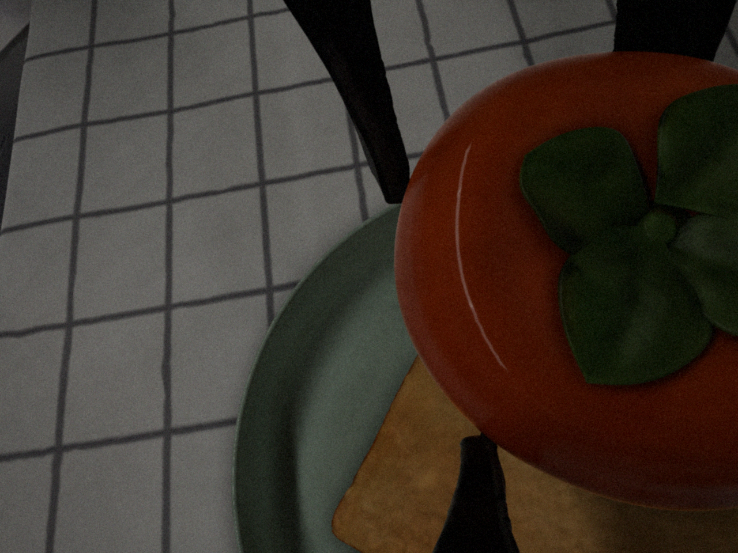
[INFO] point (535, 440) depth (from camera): 9.3 centimeters
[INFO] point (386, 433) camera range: 17.3 centimeters
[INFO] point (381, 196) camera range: 23.2 centimeters
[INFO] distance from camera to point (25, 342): 22.6 centimeters
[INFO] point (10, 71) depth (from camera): 31.4 centimeters
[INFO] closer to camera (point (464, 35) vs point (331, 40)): point (331, 40)
